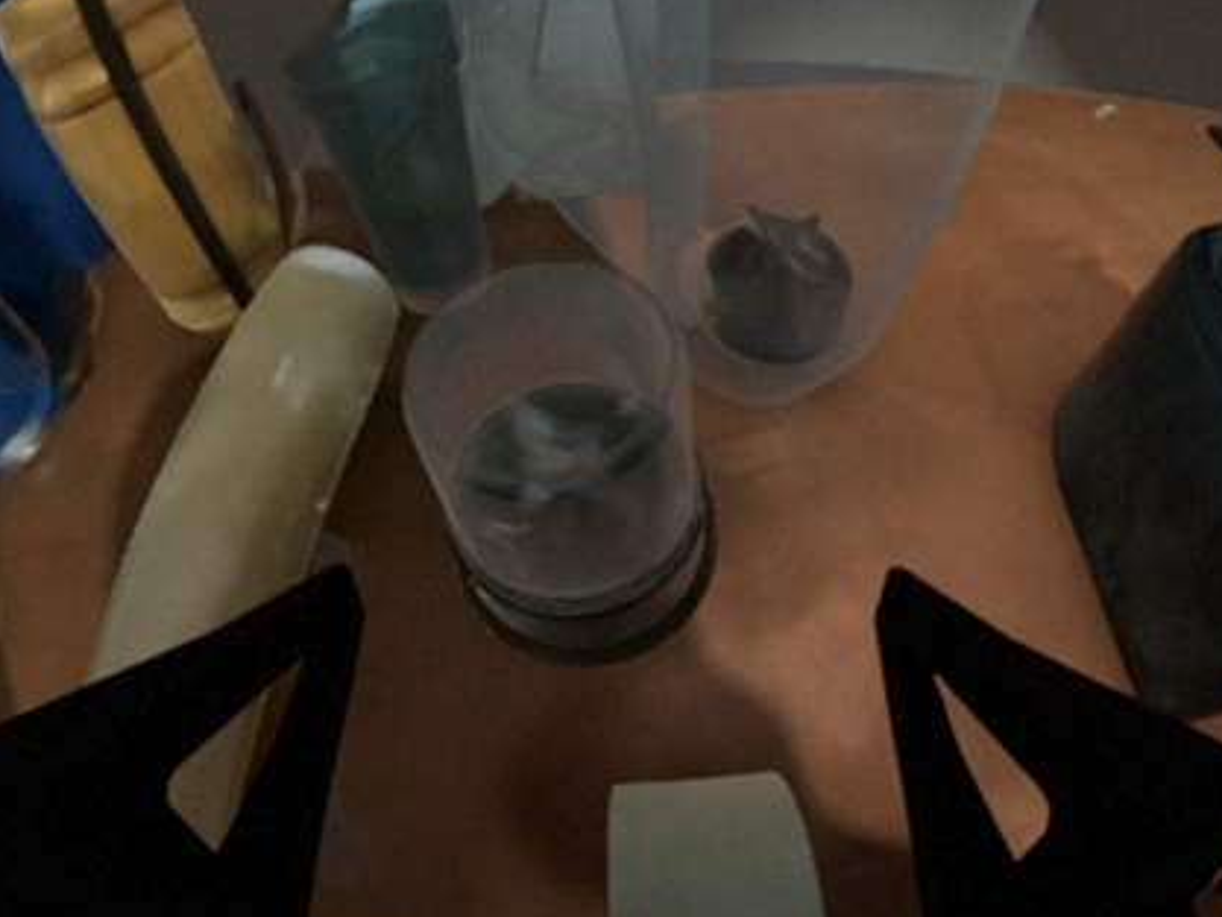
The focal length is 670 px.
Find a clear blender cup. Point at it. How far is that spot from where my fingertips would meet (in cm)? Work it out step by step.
Where the fingertips would meet: at (613, 598), depth ≈ 11.8 cm
Clear blender cup: at (602, 484), depth ≈ 14.2 cm
Forward = object depth - fingertip depth = 14.2 - 11.8 = 2.4 cm
Right of the fingertips ≈ -0.4 cm
Down from the fingertips ≈ -1.9 cm
Straight-line distance = √(forward² + right² + down²) = √(2.4² + (-0.4)² + (-1.9)²) = 3.1 cm
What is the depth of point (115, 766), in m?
0.05
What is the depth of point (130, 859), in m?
0.05
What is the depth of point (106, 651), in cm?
15.8
